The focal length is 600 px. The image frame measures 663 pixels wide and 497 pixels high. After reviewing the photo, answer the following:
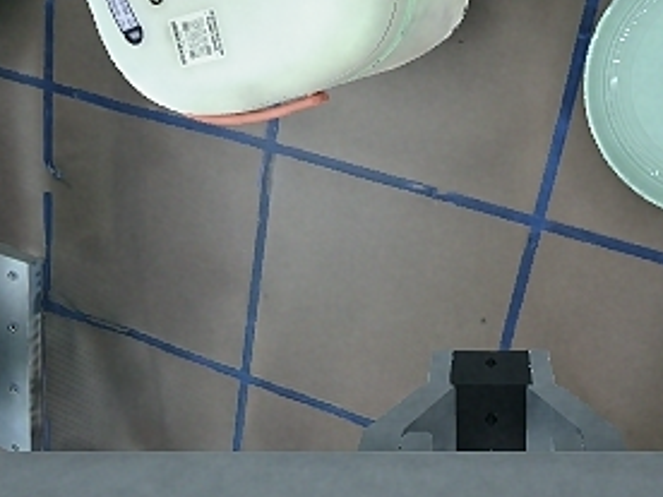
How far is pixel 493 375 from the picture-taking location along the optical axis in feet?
0.462

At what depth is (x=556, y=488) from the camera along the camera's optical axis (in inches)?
3.75

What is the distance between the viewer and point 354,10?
11.10 inches

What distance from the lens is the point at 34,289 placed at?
74.7cm

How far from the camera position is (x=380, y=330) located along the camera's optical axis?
1.896ft

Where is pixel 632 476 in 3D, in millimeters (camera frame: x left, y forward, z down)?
(-48, 94, 36)

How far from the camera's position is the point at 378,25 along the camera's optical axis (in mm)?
288

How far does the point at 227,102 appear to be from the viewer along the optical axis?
340 millimetres

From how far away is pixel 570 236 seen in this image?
45.9 centimetres

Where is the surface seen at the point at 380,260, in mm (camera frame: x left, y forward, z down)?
(-49, 550, 7)

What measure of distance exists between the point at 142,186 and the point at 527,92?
1.267ft

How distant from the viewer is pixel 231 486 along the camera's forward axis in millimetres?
109

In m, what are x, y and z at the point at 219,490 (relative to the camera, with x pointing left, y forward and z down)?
(0.015, 0.108, 0.036)
